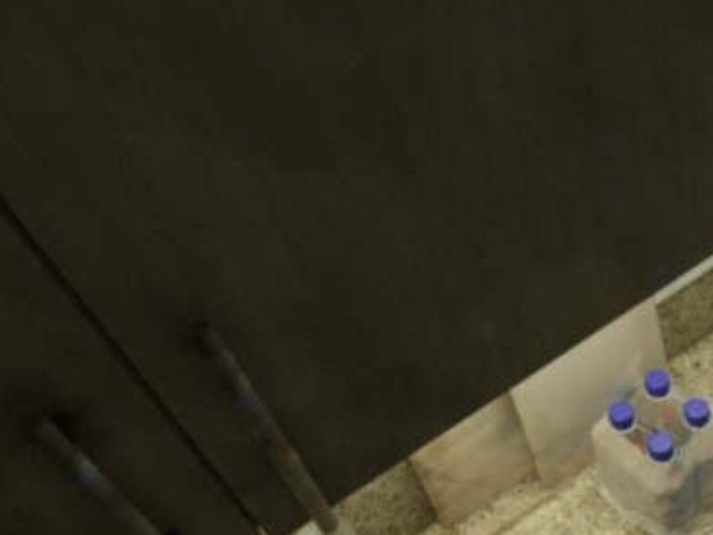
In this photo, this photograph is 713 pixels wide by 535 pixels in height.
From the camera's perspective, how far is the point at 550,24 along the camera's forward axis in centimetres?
42.9

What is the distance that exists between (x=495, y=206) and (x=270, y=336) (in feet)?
0.484

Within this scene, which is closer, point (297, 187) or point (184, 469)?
point (297, 187)

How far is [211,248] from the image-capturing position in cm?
41.4

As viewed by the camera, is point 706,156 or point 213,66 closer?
point 213,66

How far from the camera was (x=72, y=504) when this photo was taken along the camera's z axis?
0.464m

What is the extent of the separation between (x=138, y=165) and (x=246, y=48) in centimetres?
6.9

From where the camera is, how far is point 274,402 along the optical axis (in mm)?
490

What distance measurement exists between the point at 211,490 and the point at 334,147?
0.222m

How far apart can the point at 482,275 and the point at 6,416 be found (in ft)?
0.875

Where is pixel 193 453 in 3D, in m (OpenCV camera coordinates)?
(-0.090, 0.104, 0.485)

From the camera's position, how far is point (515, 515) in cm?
114.7

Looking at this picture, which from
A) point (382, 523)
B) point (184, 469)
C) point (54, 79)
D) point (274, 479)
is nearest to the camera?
point (54, 79)

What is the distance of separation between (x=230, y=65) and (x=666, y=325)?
96.5 centimetres

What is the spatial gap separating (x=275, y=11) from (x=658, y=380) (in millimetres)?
808

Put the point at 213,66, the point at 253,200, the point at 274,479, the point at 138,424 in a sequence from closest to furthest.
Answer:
the point at 213,66 < the point at 253,200 < the point at 138,424 < the point at 274,479

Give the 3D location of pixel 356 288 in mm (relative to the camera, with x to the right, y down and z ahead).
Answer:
(0, 12, 470)

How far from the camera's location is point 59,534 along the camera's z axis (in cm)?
47.2

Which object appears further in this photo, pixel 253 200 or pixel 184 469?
pixel 184 469

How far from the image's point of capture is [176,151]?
0.379m

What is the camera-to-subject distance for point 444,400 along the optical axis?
559mm

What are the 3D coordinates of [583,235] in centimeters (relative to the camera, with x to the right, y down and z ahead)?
(14.7, -2.1, 53.2)

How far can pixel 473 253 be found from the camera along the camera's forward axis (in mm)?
496
